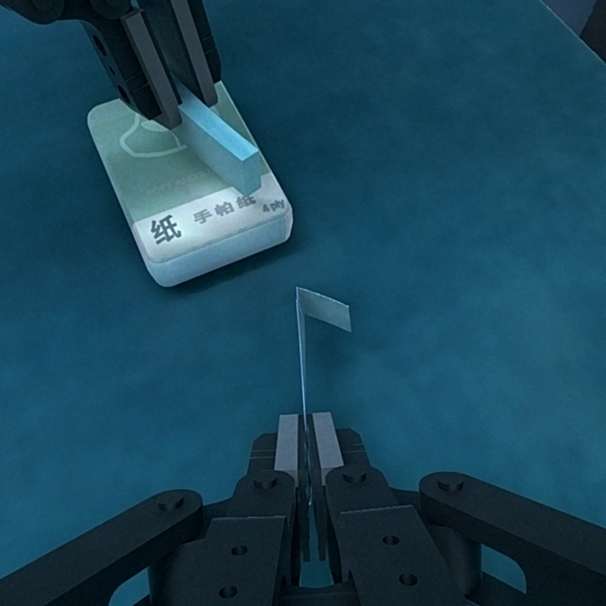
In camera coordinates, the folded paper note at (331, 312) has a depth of 6.7 in.
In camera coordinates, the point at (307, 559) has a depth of 4.8 in.
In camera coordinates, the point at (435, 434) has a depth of 6.9 in.
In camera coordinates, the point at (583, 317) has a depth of 7.7 in.
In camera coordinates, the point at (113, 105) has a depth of 8.4 in.
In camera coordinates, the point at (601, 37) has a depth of 12.0 in.
